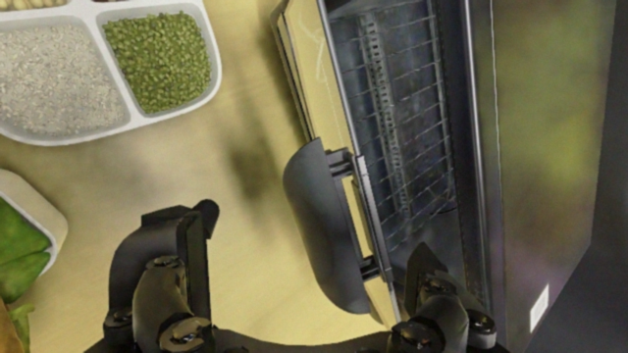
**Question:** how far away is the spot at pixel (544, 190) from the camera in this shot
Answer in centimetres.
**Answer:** 21.4 cm

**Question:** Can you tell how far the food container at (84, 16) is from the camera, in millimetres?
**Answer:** 185 mm

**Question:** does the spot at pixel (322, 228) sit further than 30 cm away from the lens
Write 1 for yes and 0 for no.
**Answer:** 0

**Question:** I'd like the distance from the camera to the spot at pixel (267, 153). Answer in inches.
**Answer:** 11.7 in

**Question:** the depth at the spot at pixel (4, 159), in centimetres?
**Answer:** 18.8 cm

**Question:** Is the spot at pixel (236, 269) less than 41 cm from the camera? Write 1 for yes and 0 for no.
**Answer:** 1

